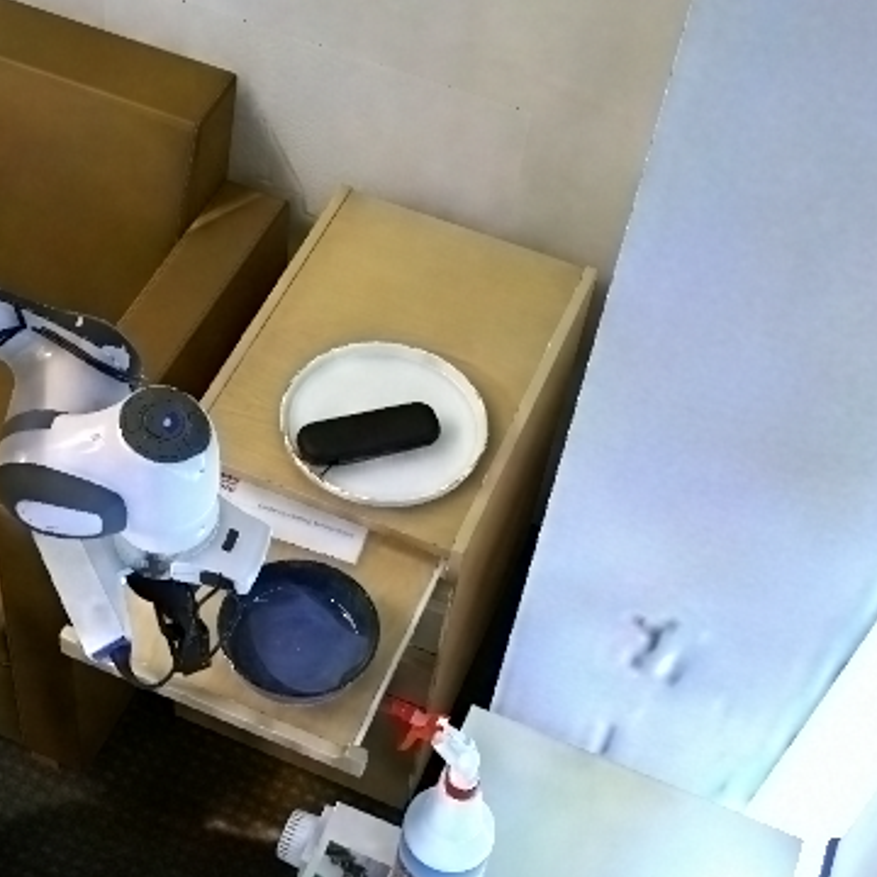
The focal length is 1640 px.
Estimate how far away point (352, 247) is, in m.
2.314
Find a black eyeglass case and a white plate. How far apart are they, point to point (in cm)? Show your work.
Black eyeglass case: pixel (415, 429), depth ≈ 205.4 cm
White plate: pixel (371, 366), depth ≈ 216.4 cm
Difference in the image plane ≈ 10.0 cm
Depth difference = 216.4 - 205.4 = 11.0 cm
Straight-line distance = sqrt(difference in the image plane^2 + depth difference^2) = sqrt(10.0^2 + 11.0^2) = 14.9 cm
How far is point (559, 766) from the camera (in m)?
1.764
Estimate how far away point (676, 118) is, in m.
1.152
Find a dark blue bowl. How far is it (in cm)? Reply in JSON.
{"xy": [303, 622], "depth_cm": 194.5}
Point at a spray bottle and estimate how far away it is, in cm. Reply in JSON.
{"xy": [429, 851], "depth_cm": 152.0}
